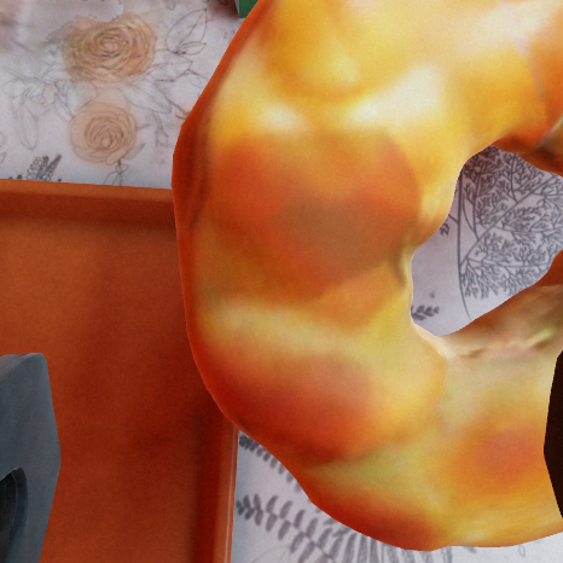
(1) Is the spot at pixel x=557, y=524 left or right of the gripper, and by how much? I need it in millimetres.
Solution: 44 right
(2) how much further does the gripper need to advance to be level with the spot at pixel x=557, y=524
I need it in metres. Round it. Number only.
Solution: 0.03
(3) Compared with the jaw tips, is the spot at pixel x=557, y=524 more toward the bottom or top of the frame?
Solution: bottom
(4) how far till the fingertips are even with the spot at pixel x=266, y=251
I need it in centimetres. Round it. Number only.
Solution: 3
